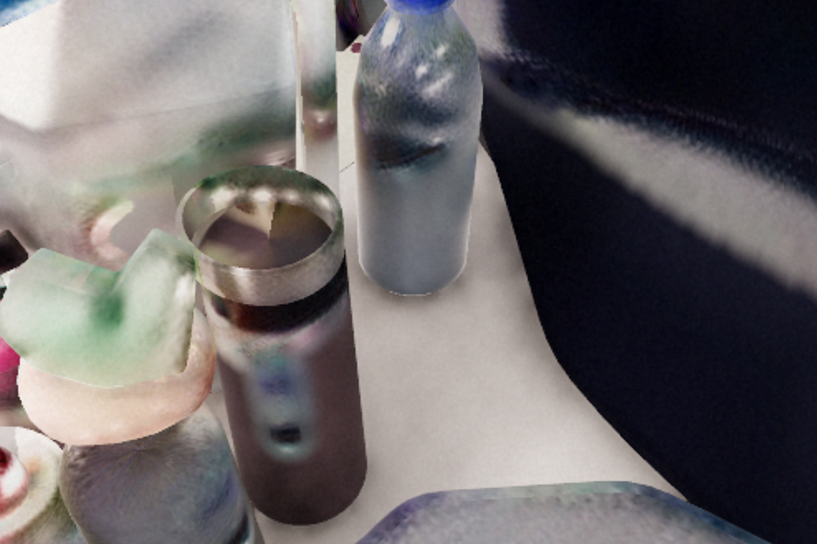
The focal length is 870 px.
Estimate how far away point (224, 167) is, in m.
0.339
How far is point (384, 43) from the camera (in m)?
0.395
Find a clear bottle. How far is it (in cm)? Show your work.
Location: (415, 131)
Edge pixels: (354, 150), (477, 150)
Apparent size = 477 - 354 = 123 px
True size ≈ 6.2 cm
Depth = focal length · true size / apparent size = 870 · 6.2 / 123 = 43.9 cm
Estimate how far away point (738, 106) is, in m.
0.450
